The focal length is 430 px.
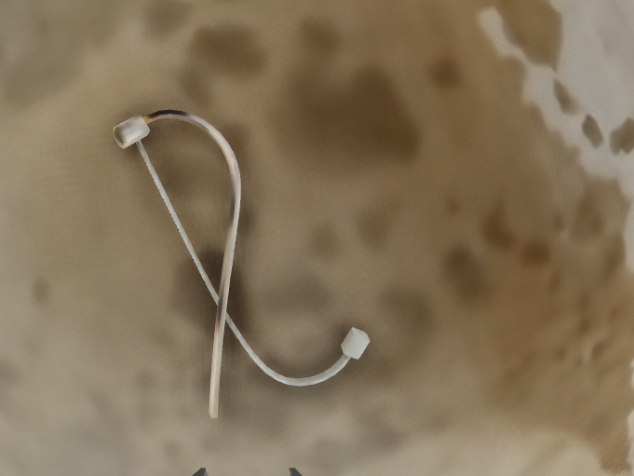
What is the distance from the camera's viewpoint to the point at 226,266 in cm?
13.7

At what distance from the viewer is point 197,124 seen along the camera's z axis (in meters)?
0.14

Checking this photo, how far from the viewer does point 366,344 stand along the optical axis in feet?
0.49

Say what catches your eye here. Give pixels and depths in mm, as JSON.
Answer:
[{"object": "white cable tie", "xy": [351, 345], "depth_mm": 149}]

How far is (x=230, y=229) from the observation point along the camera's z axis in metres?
0.14

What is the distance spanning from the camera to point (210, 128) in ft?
0.45

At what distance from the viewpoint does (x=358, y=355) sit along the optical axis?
0.494 feet

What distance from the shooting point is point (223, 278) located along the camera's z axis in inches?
5.41

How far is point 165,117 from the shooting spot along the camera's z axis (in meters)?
0.13
